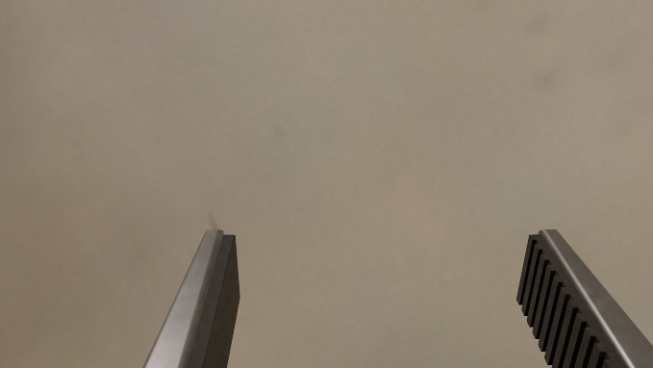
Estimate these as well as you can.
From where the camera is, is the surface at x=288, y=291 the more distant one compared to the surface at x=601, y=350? Yes
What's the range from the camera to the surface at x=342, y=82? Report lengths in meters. 0.343
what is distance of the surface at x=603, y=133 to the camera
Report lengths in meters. 0.320
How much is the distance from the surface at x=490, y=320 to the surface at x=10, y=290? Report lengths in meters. 0.296
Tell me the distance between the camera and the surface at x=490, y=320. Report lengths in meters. 0.321
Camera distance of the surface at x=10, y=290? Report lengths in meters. 0.362
